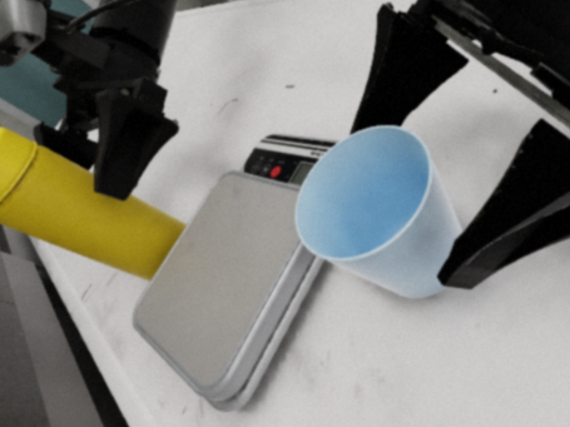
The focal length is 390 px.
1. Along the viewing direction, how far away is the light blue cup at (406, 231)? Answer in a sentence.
The camera is 153 millimeters from the light blue cup at (406, 231).
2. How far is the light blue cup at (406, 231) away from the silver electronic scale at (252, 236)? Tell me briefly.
Around 155 millimeters.
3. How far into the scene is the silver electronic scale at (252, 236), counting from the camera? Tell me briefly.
290 millimeters, roughly.
